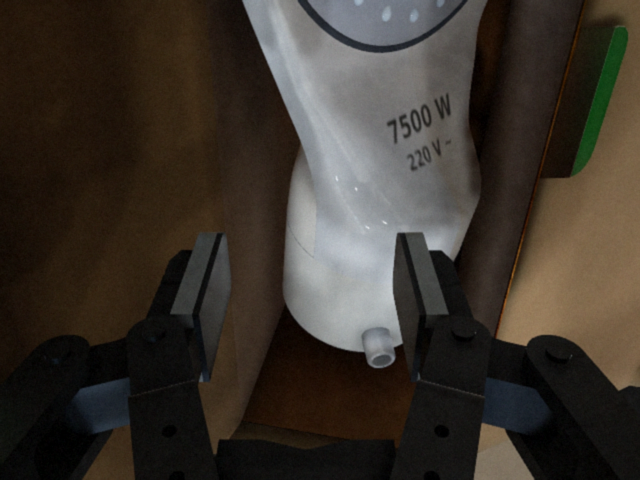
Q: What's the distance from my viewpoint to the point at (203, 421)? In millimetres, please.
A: 93 millimetres.
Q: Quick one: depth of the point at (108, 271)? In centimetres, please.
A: 17.0 centimetres.
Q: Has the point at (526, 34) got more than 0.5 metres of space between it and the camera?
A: Nope.
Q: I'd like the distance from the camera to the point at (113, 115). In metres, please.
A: 0.157 metres.
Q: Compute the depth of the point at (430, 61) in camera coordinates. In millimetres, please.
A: 259 millimetres.
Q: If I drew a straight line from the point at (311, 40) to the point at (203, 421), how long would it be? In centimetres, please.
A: 15.0 centimetres.
